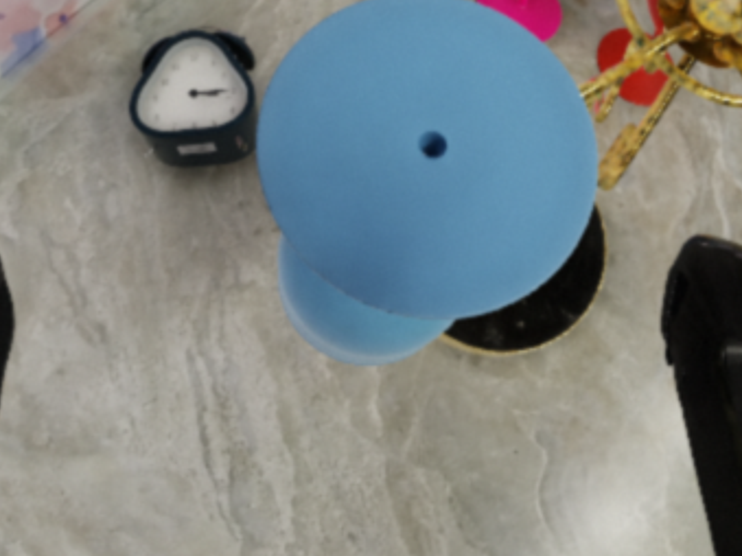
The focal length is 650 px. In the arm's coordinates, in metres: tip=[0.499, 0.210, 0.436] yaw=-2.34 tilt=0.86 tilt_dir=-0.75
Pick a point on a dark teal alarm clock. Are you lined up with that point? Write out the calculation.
Dark teal alarm clock: at (206, 84)
Spot straight below the gripper: (332, 391)
Gap right in the picture: about -0.085 m
Gap up in the picture: about 0.202 m
Picture right, in the arm's axes = (cos(yaw), sin(yaw)) = (cos(-2.34), sin(-2.34)) = (-0.696, -0.718)
Picture up, in the arm's axes = (-sin(yaw), cos(yaw)) = (0.718, -0.696)
Move = gap right * picture right + gap up * picture up = -0.085 * (-0.696, -0.718) + 0.202 * (0.718, -0.696) = (0.204, -0.080) m
Goal = tip + move = (0.499, 0.210) + (0.204, -0.080) = (0.703, 0.130) m
Distance to move = sqrt(0.204^2 + (-0.080)^2) = 0.219 m
Lined up (within 0.02 m)? 0.219 >= 0.02, so no
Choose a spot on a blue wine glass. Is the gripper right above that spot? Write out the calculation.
Blue wine glass: at (371, 152)
Spot straight below the gripper: (332, 391)
Gap right in the picture: about 0.007 m
Gap up in the picture: about 0.039 m
Picture right, in the arm's axes = (cos(yaw), sin(yaw)) = (cos(-2.34), sin(-2.34)) = (-0.696, -0.718)
Picture up, in the arm's axes = (-sin(yaw), cos(yaw)) = (0.718, -0.696)
Move = gap right * picture right + gap up * picture up = 0.007 * (-0.696, -0.718) + 0.039 * (0.718, -0.696) = (0.023, -0.032) m
Goal = tip + move = (0.499, 0.210) + (0.023, -0.032) = (0.522, 0.178) m
Distance to move = sqrt(0.023^2 + (-0.032)^2) = 0.039 m
Lined up (within 0.02 m)? 0.039 >= 0.02, so no
